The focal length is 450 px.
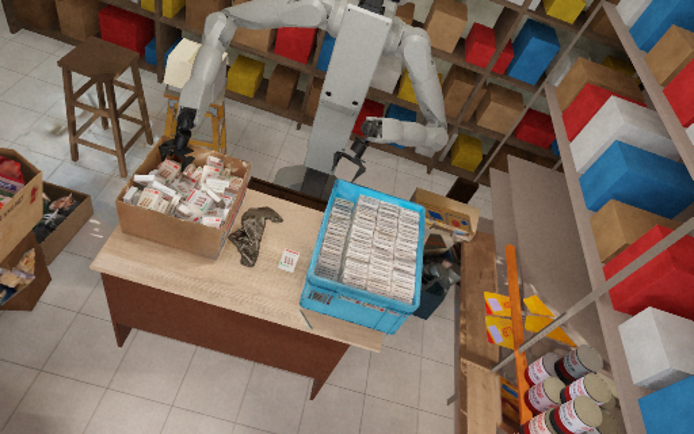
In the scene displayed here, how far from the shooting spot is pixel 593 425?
61.93 inches

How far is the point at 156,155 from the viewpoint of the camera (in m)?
1.92

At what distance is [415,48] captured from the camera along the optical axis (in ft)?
5.91

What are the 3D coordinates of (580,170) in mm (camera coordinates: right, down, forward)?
(1103, -221, 2138)

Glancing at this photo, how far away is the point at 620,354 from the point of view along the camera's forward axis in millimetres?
1518

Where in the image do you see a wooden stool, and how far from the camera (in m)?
(115,61), 2.533 m

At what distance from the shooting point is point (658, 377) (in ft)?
4.60

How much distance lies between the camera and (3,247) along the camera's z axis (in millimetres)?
1896

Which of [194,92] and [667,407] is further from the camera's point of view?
[194,92]

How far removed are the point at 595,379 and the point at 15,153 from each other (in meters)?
2.52

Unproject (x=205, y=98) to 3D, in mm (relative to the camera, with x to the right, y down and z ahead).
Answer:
(-573, -479, 1832)

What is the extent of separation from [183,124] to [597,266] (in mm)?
1716

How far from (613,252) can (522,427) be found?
2.567 feet

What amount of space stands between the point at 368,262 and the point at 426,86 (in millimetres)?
778

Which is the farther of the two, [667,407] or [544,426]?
[544,426]

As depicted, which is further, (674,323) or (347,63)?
(347,63)

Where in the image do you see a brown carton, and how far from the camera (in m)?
[449, 209], 2.761 m

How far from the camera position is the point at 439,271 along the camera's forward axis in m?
2.67

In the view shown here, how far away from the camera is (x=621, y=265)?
1.67 meters

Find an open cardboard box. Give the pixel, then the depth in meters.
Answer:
(186, 238), 1.771 meters

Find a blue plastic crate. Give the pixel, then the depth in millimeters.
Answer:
(346,261), 1771 millimeters
